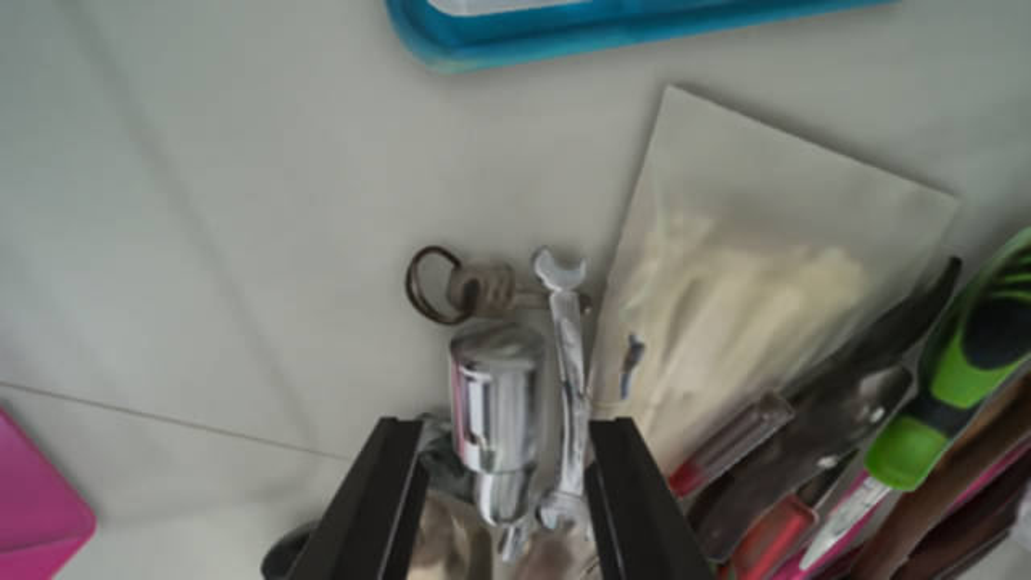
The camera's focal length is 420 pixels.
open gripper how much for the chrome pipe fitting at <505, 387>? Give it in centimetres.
3.1 cm.
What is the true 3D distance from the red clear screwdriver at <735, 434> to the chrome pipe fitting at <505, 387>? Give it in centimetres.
8.5 cm.
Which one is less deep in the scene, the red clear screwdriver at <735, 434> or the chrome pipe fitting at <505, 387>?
The chrome pipe fitting.
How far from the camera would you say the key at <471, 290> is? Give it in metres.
0.139 m.
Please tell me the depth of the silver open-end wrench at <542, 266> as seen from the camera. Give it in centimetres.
13.6 cm.
